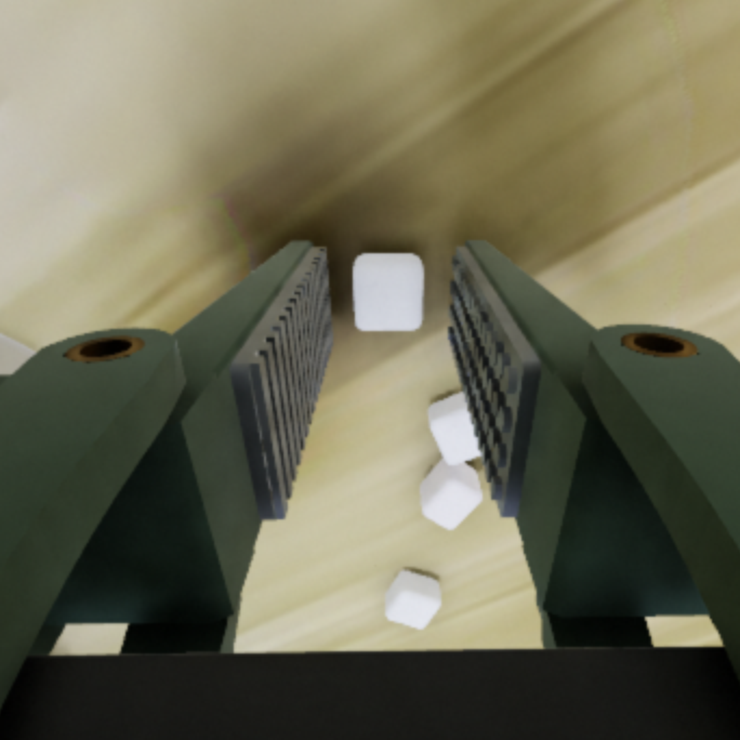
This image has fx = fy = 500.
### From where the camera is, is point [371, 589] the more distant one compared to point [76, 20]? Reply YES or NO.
YES

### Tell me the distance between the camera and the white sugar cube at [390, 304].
In camera coordinates, the white sugar cube at [390, 304] has a depth of 4.8 in.

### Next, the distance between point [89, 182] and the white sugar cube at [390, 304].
A straight line from point [89, 182] to the white sugar cube at [390, 304] would be 2.9 in long.

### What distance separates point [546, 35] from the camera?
Seen from the camera, point [546, 35] lies at a depth of 4.5 in.

